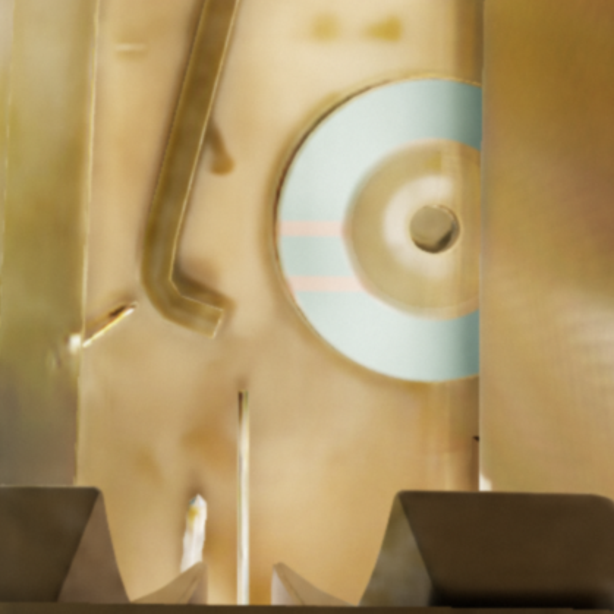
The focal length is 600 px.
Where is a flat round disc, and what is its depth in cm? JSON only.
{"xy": [435, 308], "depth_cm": 19.5}
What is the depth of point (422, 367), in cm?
19.5
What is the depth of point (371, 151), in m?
0.197
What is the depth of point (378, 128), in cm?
19.7
